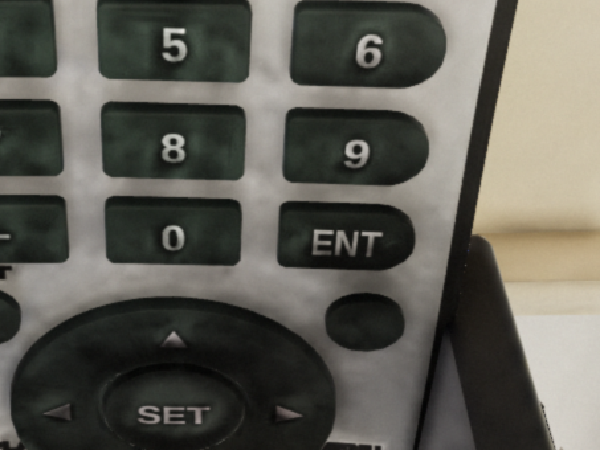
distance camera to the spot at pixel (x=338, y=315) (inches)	4.5
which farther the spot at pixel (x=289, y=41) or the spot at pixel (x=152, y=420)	spot at pixel (x=152, y=420)
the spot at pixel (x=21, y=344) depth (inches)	4.6
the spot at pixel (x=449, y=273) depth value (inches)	4.5
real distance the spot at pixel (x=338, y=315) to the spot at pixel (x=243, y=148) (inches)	0.8
